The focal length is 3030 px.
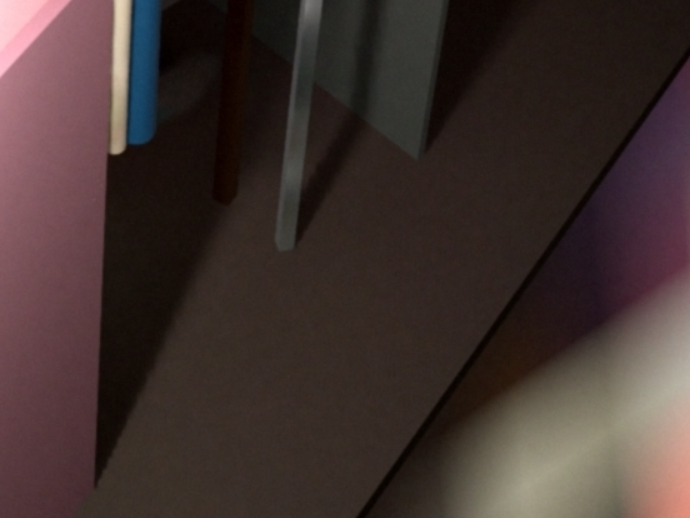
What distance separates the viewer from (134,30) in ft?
14.126

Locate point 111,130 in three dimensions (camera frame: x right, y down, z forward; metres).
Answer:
(-0.341, -0.188, 4.436)

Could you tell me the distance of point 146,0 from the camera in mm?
4259

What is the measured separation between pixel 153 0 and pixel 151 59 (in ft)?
0.403

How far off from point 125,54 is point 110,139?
0.183 metres

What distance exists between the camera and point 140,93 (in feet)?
14.461

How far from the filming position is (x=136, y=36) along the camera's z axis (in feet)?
14.156

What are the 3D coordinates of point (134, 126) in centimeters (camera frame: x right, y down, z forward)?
(-31.0, -19.4, 446.4)

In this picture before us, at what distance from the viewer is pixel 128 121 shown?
445.9 centimetres

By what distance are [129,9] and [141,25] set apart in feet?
0.184

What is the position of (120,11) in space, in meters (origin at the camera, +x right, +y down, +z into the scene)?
(-0.314, -0.345, 4.240)

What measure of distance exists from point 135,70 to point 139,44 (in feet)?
0.183

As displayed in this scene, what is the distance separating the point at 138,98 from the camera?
14.487 feet

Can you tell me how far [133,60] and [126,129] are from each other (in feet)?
0.499

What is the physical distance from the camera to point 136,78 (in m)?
4.382

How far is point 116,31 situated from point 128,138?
0.844 ft

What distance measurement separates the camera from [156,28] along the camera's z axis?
4320 millimetres

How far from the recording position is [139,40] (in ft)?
14.175
